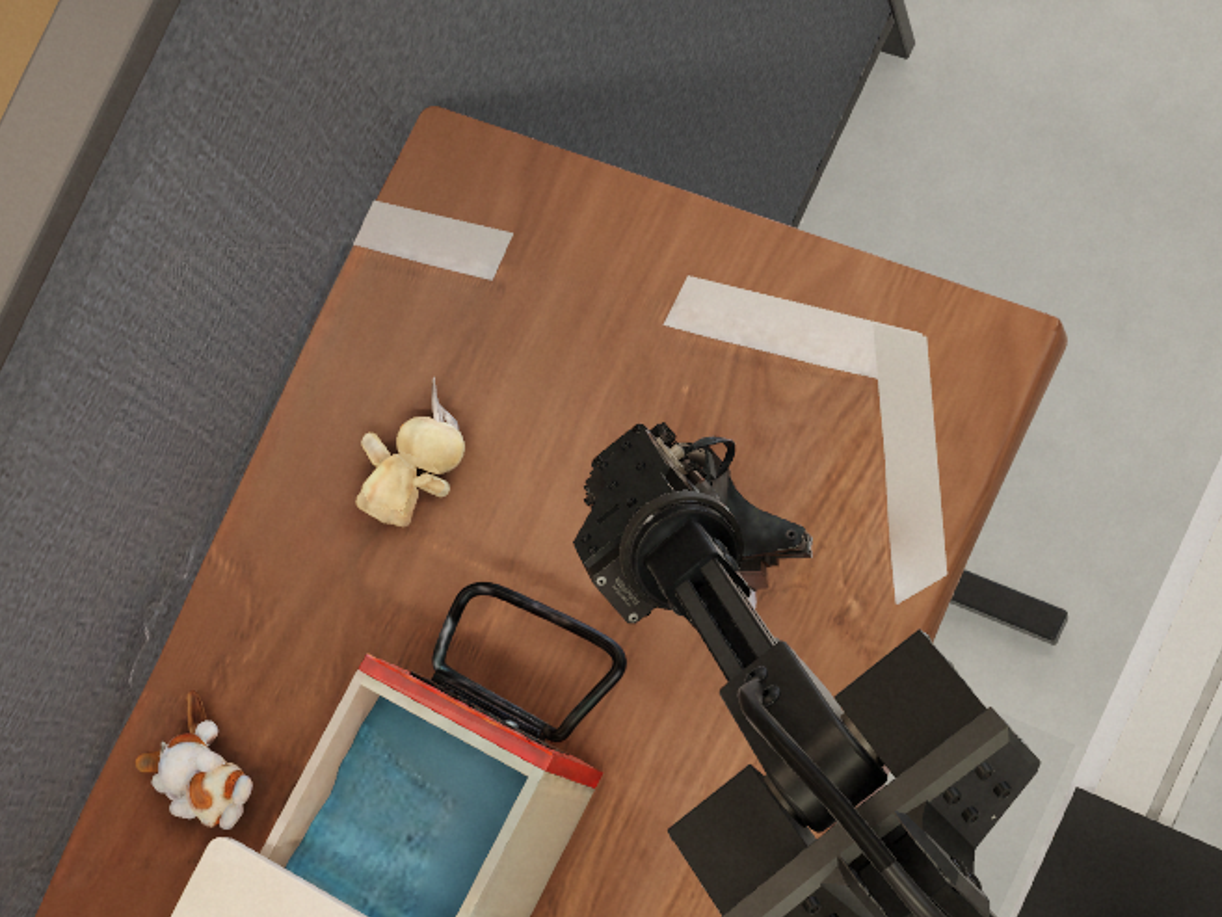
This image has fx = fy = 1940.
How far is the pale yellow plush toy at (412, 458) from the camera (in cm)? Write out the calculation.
Real size ≈ 7.2 cm
Edge pixels: (357, 505), (457, 422)
Apparent size = √((457 − 357)² + (505 − 422)²) = 130 px
Distance = focal length × real size / apparent size = 1940 × 7.2 / 130 = 107.4 cm
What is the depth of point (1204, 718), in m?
0.906
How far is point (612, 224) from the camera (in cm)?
108.4
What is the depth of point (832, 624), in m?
0.997
